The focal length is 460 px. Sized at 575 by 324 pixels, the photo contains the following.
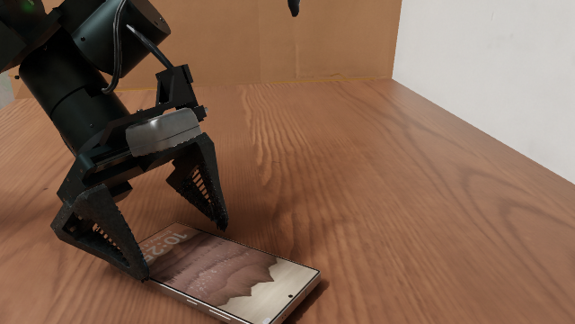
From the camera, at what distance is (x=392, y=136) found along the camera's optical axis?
0.690 meters

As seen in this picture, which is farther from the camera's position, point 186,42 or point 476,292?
point 186,42

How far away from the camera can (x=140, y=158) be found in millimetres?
393

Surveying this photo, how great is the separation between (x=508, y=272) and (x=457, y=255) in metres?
0.041

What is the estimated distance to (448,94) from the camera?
2.642 ft

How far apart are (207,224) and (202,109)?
14.2cm

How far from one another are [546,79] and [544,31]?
0.195ft

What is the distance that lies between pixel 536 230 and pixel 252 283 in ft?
0.908

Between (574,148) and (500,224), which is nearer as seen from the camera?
(500,224)

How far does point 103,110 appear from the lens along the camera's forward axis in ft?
1.241

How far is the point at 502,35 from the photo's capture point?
0.653 metres

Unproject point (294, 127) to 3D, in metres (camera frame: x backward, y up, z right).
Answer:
(-0.737, 0.055, 0.011)

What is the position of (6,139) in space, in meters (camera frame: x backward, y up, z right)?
(-0.700, 0.033, -0.426)

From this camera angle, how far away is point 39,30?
36.4 centimetres

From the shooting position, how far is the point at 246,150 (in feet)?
2.110

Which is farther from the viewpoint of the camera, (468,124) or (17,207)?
(468,124)

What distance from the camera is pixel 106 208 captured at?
13.08 inches
